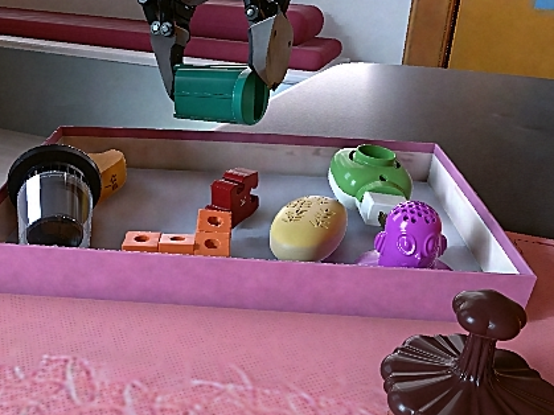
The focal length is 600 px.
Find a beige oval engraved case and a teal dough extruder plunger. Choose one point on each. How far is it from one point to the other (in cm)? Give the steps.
Beige oval engraved case: pixel (300, 229), depth ≈ 34.4 cm
Teal dough extruder plunger: pixel (201, 98), depth ≈ 40.0 cm
Difference across the image ≈ 10.0 cm
Depth difference = 40.0 − 34.4 = 5.6 cm
Distance = √(difference across the image² + depth difference²) = √(10.0² + 5.6²) = 11.5 cm
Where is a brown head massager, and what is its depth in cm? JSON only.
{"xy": [496, 410], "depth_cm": 21.3}
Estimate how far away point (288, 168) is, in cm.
48.1
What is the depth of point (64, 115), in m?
2.214
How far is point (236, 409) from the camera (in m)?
0.256
